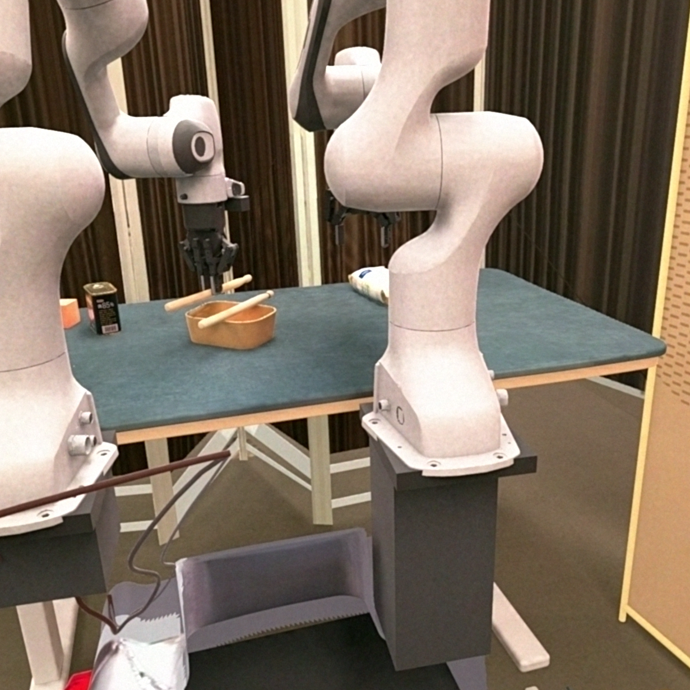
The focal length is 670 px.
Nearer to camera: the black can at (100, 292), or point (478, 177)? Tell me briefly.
Point (478, 177), by the look of it.
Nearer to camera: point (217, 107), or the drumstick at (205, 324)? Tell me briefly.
The drumstick at (205, 324), by the look of it.
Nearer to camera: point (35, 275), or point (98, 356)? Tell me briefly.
Point (35, 275), by the look of it.
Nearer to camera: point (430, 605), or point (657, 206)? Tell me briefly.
Point (430, 605), by the look of it.
